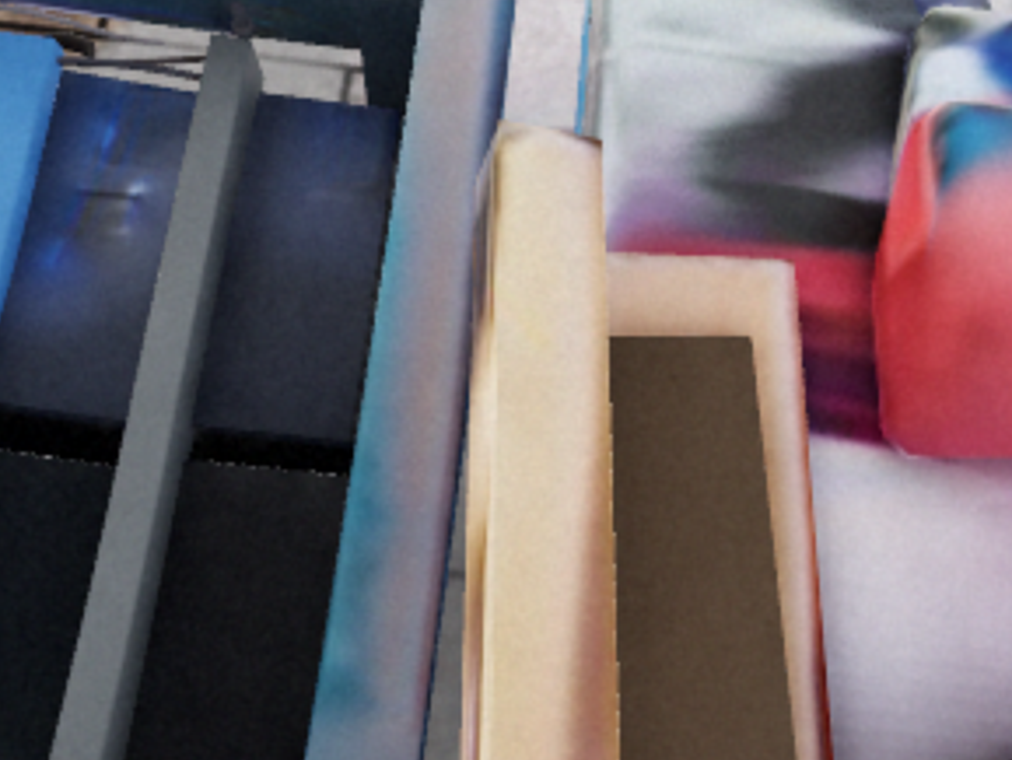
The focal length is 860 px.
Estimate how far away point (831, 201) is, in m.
0.279
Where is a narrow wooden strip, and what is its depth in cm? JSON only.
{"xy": [562, 527], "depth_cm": 15.5}
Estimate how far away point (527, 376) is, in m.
0.161
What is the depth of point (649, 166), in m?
0.276
